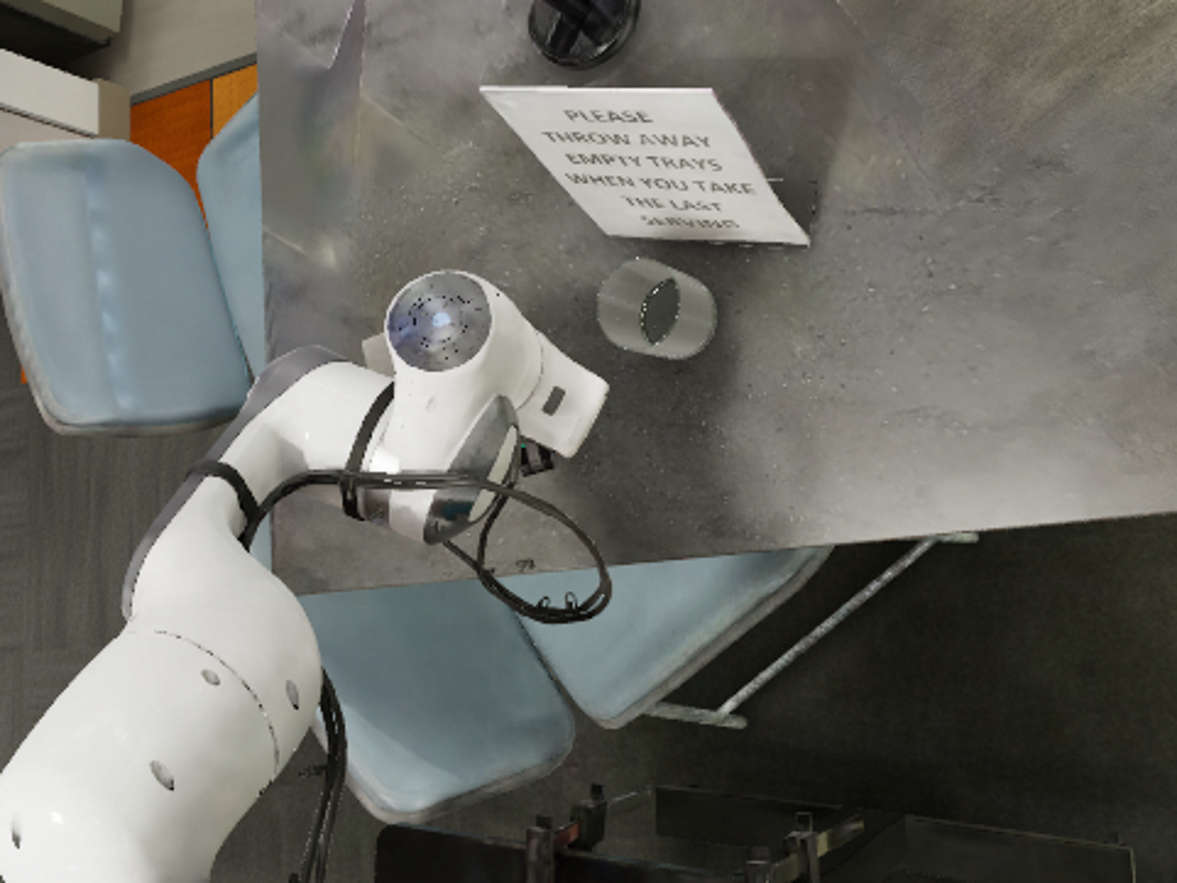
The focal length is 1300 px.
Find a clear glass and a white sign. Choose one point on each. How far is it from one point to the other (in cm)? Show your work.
Clear glass: at (679, 321), depth ≈ 110.6 cm
White sign: at (630, 160), depth ≈ 108.4 cm
Difference in the image plane ≈ 14.2 cm
Depth difference = 110.6 − 108.4 = 2.2 cm
Total distance = √(difference in the image plane² + depth difference²) = √(14.2² + 2.2²) = 14.4 cm
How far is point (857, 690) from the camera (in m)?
2.02
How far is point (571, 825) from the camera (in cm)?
117.6
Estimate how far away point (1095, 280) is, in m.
1.03
